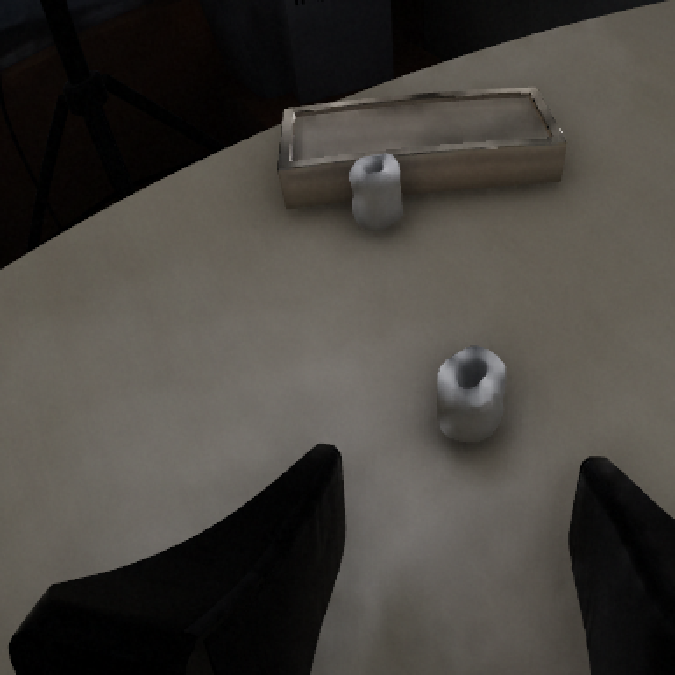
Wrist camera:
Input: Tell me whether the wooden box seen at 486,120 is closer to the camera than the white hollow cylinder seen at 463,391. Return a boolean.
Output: False
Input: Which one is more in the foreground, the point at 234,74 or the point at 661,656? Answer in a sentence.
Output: Comparing how far the point at 234,74 and the point at 661,656 are from the camera, the nearer is the point at 661,656.
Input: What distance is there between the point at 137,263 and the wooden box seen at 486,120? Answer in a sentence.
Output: The point at 137,263 and the wooden box seen at 486,120 sit about 15.0cm from each other.
